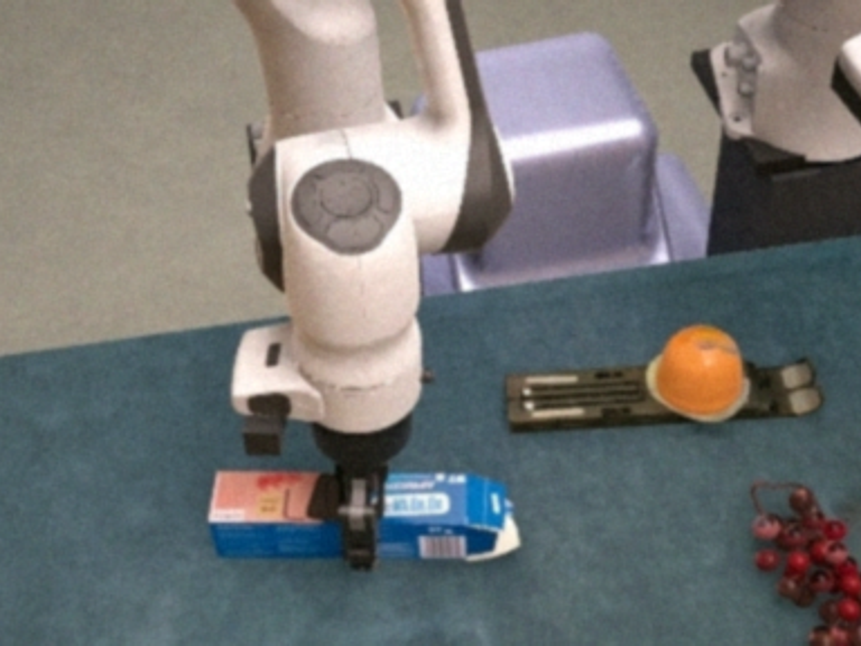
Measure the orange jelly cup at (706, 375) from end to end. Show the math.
Real size ≈ 8.1 cm
Opposite edges: (661, 353), (746, 395)
Apparent size = √((746 − 661)² + (395 − 353)²) = 95 px
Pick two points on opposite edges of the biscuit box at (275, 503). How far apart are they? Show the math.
Real size ≈ 6.7 cm
Opposite edges: (275, 473), (275, 558)
Apparent size = 558 − 473 = 85 px
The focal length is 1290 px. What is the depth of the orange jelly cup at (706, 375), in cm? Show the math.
Distance = focal length × real size / apparent size = 1290 × 8.1 / 95 = 110.0 cm
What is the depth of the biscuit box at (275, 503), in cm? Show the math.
Distance = focal length × real size / apparent size = 1290 × 6.7 / 85 = 101.7 cm
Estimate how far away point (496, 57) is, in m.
1.44
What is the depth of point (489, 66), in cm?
143.1
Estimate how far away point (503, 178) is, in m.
0.88
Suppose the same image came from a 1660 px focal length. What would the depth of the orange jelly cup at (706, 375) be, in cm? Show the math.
Distance = focal length × real size / apparent size = 1660 × 8.1 / 95 = 141.5 cm
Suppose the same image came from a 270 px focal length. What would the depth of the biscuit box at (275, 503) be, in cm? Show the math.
Distance = focal length × real size / apparent size = 270 × 6.7 / 85 = 21.3 cm
